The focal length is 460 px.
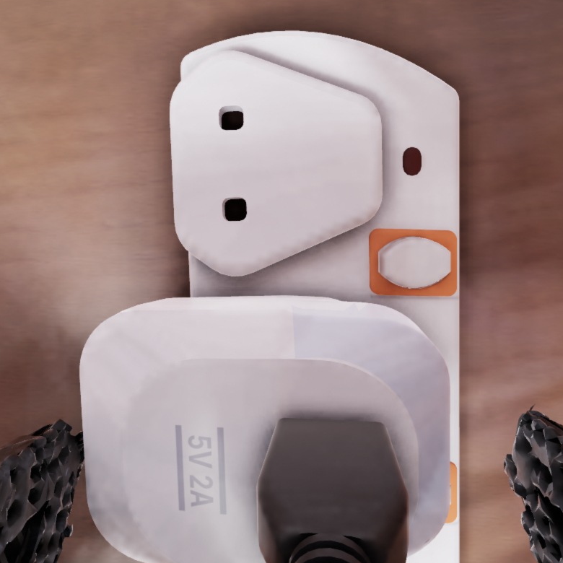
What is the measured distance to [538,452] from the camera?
0.085m

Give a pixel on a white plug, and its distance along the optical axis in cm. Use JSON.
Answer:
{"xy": [265, 131], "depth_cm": 9.6}

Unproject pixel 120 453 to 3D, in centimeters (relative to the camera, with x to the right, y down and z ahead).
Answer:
(-2.8, 3.0, 7.9)

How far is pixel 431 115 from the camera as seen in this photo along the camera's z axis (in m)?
0.103

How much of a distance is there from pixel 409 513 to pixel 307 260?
0.172 ft

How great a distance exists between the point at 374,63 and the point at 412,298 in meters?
0.053

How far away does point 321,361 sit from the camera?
0.073 meters

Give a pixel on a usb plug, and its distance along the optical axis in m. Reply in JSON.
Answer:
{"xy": [329, 489], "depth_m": 0.051}

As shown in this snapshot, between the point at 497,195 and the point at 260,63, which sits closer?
the point at 260,63

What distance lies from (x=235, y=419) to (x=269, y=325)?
16 millimetres

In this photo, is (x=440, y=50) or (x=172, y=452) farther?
(x=440, y=50)

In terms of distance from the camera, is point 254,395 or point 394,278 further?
point 394,278

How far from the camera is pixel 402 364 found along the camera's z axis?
0.076 m

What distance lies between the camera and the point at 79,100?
4.97 inches

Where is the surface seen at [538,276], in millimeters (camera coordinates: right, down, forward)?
(71, -2, 132)

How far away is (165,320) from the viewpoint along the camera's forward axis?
0.265 feet

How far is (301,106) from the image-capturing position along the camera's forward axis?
0.313 ft

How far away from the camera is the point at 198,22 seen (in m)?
0.124
